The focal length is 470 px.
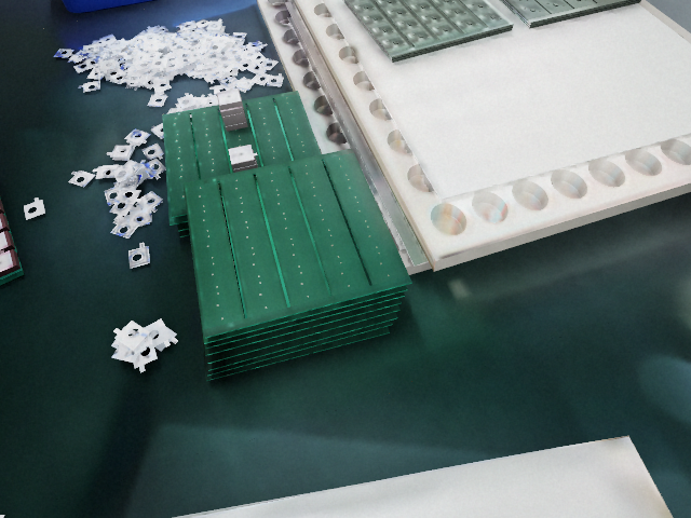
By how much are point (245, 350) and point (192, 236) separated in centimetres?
7.4

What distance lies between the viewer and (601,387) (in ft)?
0.897

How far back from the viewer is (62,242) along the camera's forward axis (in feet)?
1.152

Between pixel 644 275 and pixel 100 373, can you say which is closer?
pixel 100 373

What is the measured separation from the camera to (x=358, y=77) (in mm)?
393

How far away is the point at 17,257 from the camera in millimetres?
341

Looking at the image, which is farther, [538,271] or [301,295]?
[538,271]

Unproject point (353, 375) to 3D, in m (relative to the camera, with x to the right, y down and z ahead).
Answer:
(0.005, 0.070, 0.284)

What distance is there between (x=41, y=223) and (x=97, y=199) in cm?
4.3

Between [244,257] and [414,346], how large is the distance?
117 millimetres

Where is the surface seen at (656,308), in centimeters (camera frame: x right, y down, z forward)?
(20.2, 3.2, 30.1)

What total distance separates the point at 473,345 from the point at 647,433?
0.103m

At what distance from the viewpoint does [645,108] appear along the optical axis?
0.347 m

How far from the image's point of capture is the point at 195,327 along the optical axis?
307 millimetres

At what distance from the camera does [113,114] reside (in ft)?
1.420

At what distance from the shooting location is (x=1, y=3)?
21.90 inches

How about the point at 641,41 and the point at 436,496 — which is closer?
the point at 436,496
